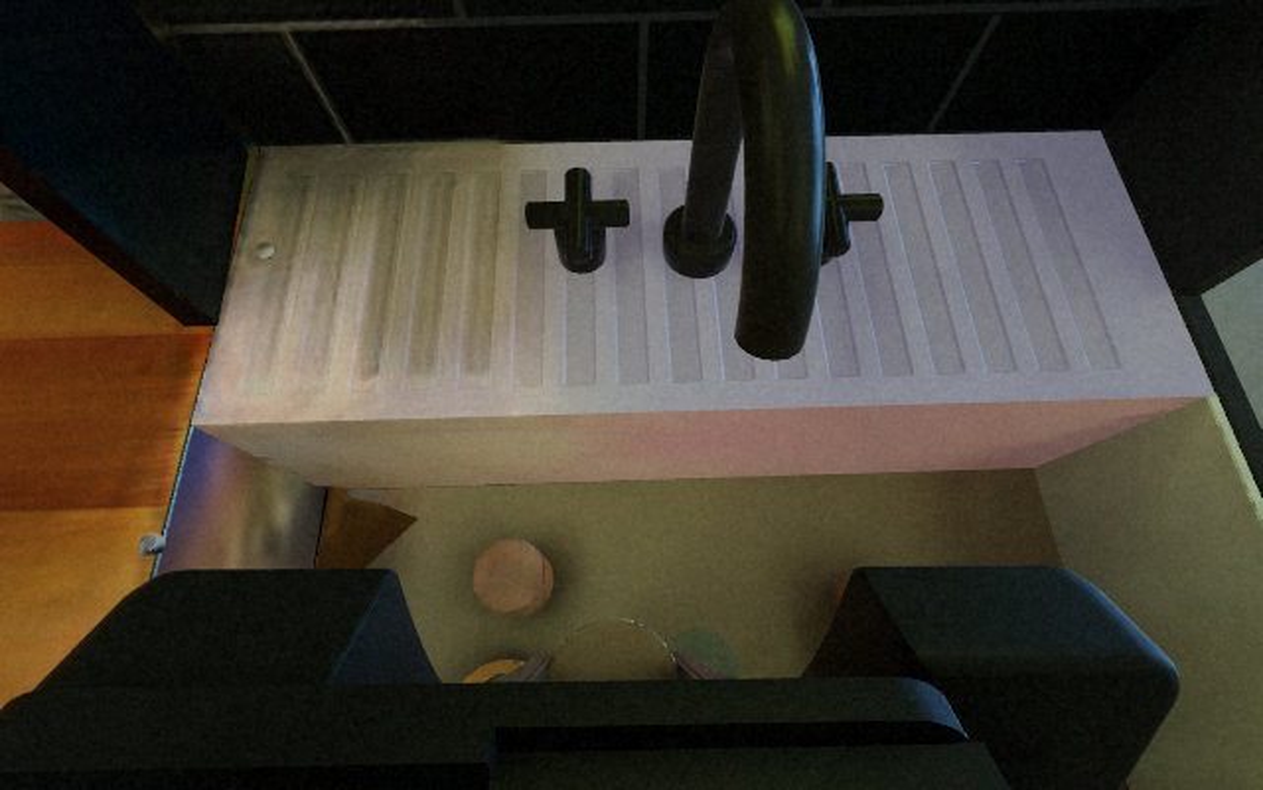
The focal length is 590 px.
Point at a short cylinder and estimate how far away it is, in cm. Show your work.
Location: (508, 577)
Edge pixels: (473, 577), (552, 577)
Size in the image = 552 − 473 = 79 px
Actual size ≈ 3.1 cm
Depth = focal length × actual size / size in the image = 590 × 3.1 / 79 = 23.2 cm
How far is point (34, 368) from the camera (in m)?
0.199
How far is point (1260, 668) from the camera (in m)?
0.185
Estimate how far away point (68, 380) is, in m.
0.198
